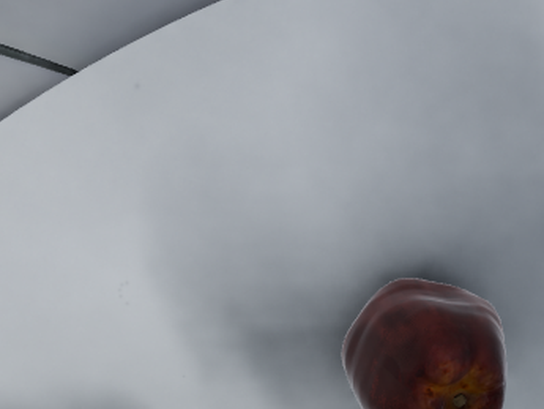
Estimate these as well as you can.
Operator: So how far is point (234, 56) from the dark red apple near (439, 335)? (Unit: centimeters)
Robot: 15.2 cm
Operator: So how far is point (486, 62) from point (210, 289)? (Unit: centimeters)
Robot: 17.9 cm
Operator: So how far is point (158, 79) from point (158, 247)? (Unit: centimeters)
Robot: 8.1 cm
Operator: So how far is point (366, 165) from point (243, 114)? (Unit: centimeters)
Robot: 6.2 cm
Operator: Work out which of the dark red apple near (439, 335) and point (243, 114) is closer to the camera.
Robot: the dark red apple near (439, 335)
Operator: Give the depth of point (366, 165) relative to the camera. (Unit: centimeters)
Robot: 21.7 cm
Operator: Along the viewing direction, how far away is point (486, 62)? (Unit: centimeters)
Robot: 21.0 cm
